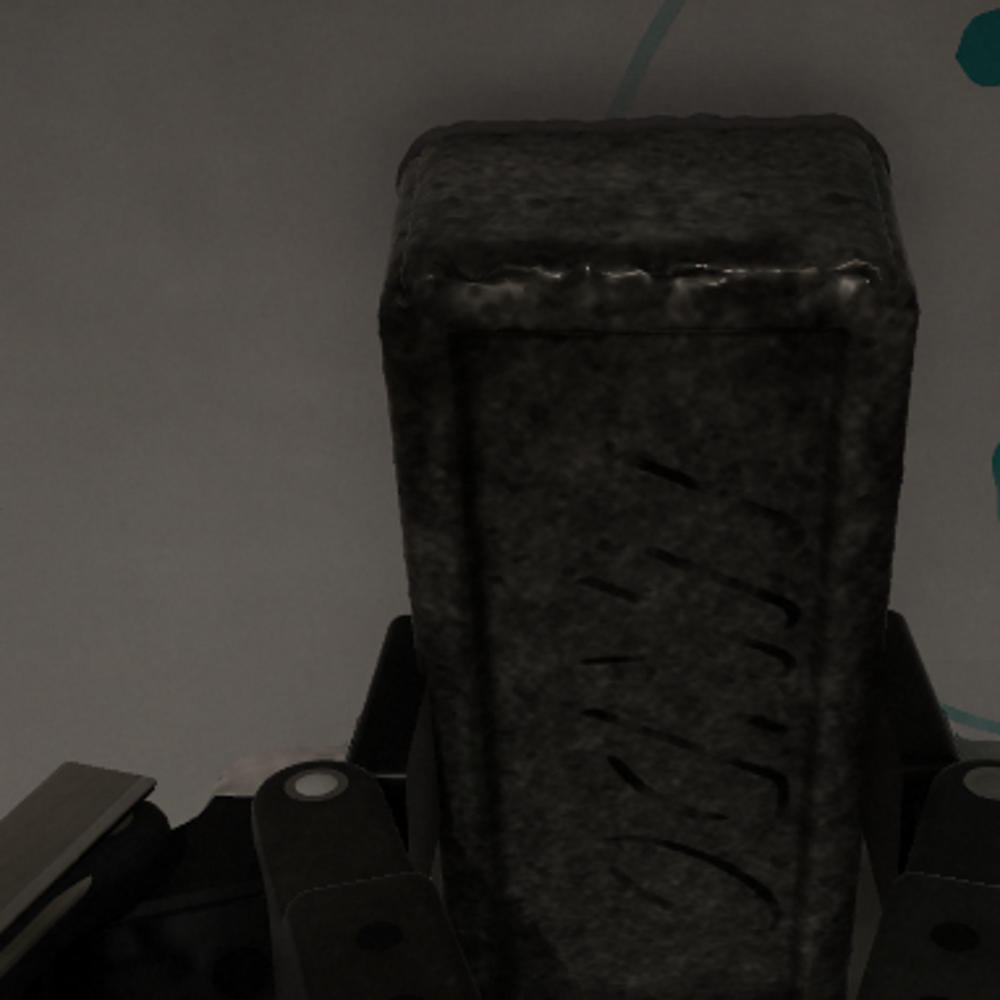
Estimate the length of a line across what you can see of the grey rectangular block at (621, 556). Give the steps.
Real size: about 5.0 cm
Edge pixels: (403, 556), (892, 556)
Apparent size = 892 - 403 = 489 px
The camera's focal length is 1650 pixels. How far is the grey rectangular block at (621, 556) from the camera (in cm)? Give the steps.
Distance from the camera = focal length * real size / apparent size = 1650 * 5.0 / 489 = 16.9 cm
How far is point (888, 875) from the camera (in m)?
0.167
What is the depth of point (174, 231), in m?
0.193
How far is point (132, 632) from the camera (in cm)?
22.8
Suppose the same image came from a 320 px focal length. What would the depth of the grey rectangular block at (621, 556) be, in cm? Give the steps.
Distance from the camera = focal length * real size / apparent size = 320 * 5.0 / 489 = 3.3 cm
